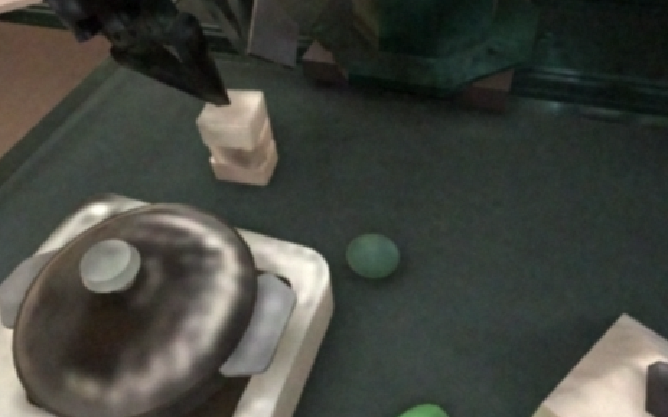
**What is the distance between the camera and the spot at pixel (132, 29)?
1. 14 centimetres
2. 24 centimetres**
2

**Find out if the dark cookware at (100, 297) is farther than 28 centimetres from the camera
1. No
2. Yes**
1

**what depth is the spot at pixel (120, 38) at
1. 15 centimetres
2. 5 centimetres
3. 25 centimetres
4. 8 centimetres**
3

**Can you tell if the block at (241, 127) is more than 20 centimetres away from the camera?
1. Yes
2. No**
1

**What distance separates the dark grey pot at (282, 300) from the camera?
1. 22 centimetres
2. 14 centimetres**
1

**Depth ordering question: the spot at pixel (378, 61) in front of the spot at pixel (23, 306) relative to the camera?
1. Yes
2. No**
2

**Pick the farther one: the spot at pixel (388, 61) or the spot at pixel (227, 364).
1. the spot at pixel (388, 61)
2. the spot at pixel (227, 364)**
1

**Length of the straight line joining the block at (241, 127) and the dark cookware at (100, 297)?
1. 24 centimetres
2. 36 centimetres
3. 16 centimetres
4. 56 centimetres**
3

